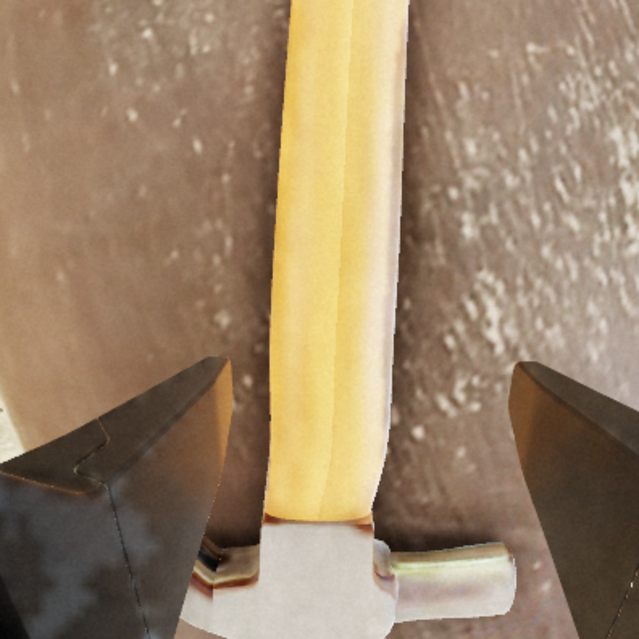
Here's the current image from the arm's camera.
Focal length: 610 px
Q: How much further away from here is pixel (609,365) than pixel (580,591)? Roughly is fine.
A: about 10cm
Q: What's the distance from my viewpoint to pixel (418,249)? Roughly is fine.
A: about 17cm
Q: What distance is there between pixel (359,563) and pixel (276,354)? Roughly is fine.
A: about 6cm
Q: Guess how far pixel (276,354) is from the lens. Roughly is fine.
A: about 16cm
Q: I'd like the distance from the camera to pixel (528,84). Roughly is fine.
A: about 16cm
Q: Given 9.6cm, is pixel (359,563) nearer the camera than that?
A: no
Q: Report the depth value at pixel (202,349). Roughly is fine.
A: about 18cm
